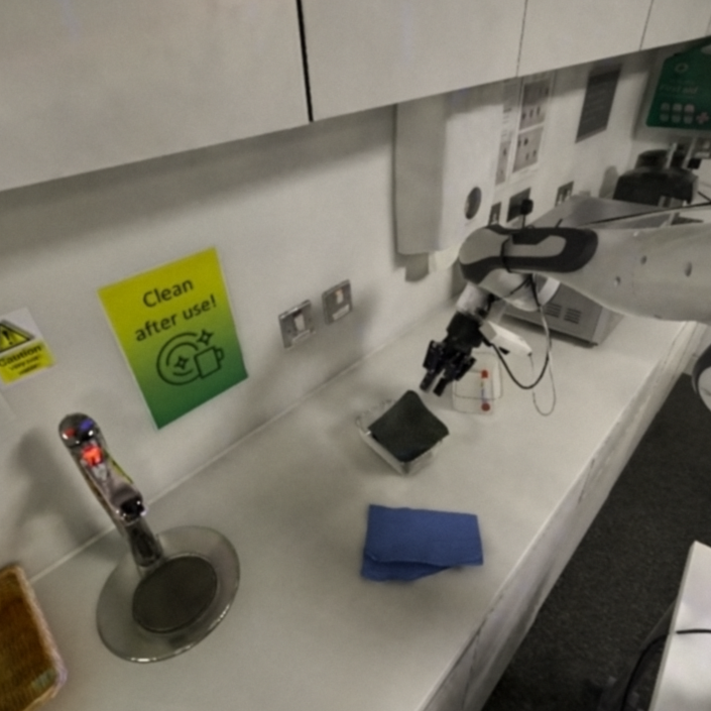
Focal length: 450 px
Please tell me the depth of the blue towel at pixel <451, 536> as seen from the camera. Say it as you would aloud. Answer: Seventy-seven centimetres
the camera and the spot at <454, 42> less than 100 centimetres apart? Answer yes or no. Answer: Yes
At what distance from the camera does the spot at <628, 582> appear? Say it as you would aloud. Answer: One hundred fifty-eight centimetres
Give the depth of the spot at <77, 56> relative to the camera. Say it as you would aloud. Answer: Thirty-one centimetres
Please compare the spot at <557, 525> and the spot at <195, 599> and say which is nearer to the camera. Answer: The spot at <195, 599>
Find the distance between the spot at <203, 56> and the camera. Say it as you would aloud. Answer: Thirty-seven centimetres
